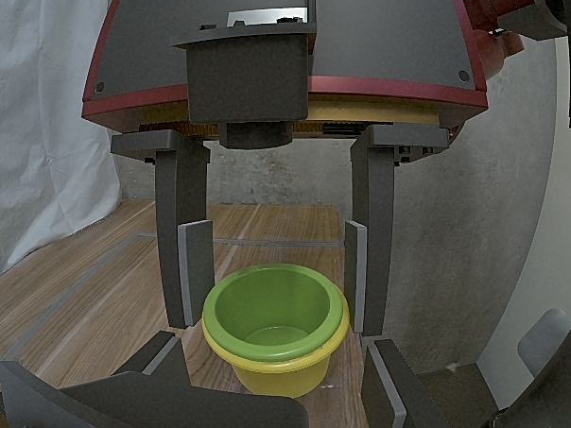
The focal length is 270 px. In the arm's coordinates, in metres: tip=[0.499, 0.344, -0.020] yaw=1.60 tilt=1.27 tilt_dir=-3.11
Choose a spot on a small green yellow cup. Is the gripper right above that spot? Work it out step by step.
Small green yellow cup: at (234, 314)
Where the gripper would land: (274, 386)
Gap right in the image: about -0.017 m
Gap up in the image: about 0.024 m
Image right, in the arm's axes = (cos(yaw), sin(yaw)) = (cos(1.60), sin(1.60)) = (-0.029, 1.000)
Image up, in the arm's axes = (-sin(yaw), cos(yaw)) = (-1.000, -0.029)
Move = gap right * image right + gap up * image up = -0.017 * (-0.029, 1.000) + 0.024 * (-1.000, -0.029) = (-0.024, -0.018) m
Goal = tip + move = (0.499, 0.344) + (-0.024, -0.018) = (0.475, 0.326) m
Length of the move = sqrt((-0.024)^2 + (-0.018)^2) = 0.030 m
Lined up (within 0.02 m)? 0.030 >= 0.02, so no
